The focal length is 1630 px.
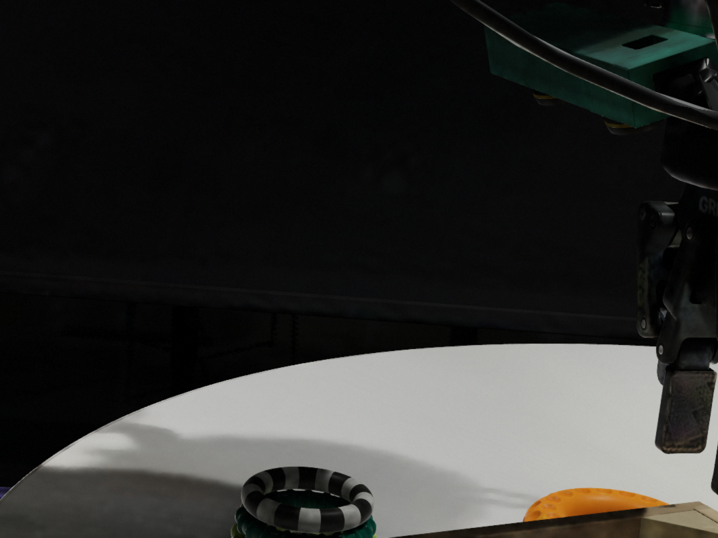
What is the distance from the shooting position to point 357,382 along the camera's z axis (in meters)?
1.018

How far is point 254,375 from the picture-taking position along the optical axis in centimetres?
101.2

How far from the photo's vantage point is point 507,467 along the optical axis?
0.895 m

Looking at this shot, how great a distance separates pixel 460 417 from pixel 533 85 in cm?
37.8

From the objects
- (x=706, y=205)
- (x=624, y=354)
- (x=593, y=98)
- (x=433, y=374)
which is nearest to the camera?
(x=593, y=98)

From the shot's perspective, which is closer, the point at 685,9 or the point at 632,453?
the point at 685,9

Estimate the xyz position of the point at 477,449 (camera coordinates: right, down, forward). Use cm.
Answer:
(6.7, 10.2, 91.9)

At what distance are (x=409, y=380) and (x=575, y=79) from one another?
46.7cm

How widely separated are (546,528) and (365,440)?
0.252m

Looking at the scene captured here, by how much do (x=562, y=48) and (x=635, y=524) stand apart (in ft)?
0.720

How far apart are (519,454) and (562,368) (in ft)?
0.602

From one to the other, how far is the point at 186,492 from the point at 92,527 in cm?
6.7

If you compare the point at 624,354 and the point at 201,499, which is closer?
the point at 201,499

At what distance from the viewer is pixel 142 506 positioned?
79.1 centimetres

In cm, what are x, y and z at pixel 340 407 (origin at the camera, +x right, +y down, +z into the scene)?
(-1.1, 8.2, 96.9)

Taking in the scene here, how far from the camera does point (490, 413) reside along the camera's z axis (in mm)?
984

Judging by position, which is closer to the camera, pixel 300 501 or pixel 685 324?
pixel 685 324

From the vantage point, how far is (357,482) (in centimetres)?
75.4

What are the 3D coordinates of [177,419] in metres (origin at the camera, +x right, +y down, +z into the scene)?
(-0.102, 0.085, 0.918)

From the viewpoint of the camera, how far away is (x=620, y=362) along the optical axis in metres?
1.122

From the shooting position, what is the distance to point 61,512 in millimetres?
775

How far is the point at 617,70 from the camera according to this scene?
0.553 meters

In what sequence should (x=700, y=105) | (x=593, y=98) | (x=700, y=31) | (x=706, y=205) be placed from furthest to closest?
(x=706, y=205) → (x=700, y=31) → (x=593, y=98) → (x=700, y=105)
